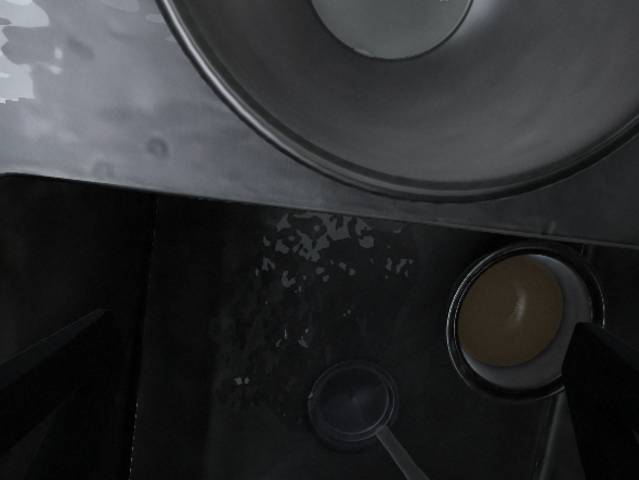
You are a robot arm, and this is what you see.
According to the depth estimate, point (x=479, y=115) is 20 cm from the camera.
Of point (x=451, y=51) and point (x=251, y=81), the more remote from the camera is point (x=451, y=51).
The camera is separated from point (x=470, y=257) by 60 cm.
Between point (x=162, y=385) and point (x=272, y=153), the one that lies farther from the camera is point (x=162, y=385).
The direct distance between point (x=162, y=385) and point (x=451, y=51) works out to 48 cm.
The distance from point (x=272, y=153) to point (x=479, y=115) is 9 cm.
